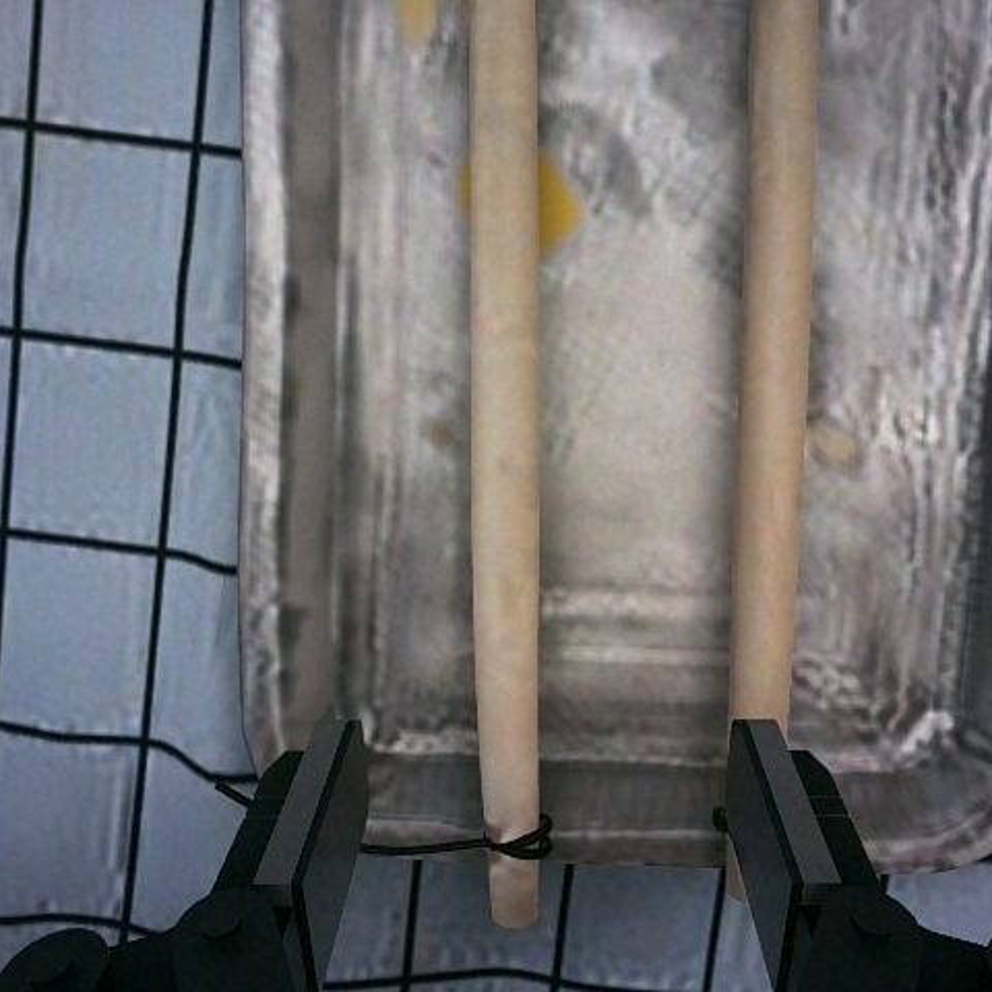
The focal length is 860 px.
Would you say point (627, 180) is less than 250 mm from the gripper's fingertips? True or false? true
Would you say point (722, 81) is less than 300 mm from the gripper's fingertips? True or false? true
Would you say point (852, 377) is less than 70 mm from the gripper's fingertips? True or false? false
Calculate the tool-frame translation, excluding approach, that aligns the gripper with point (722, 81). 40 mm right, 112 mm up
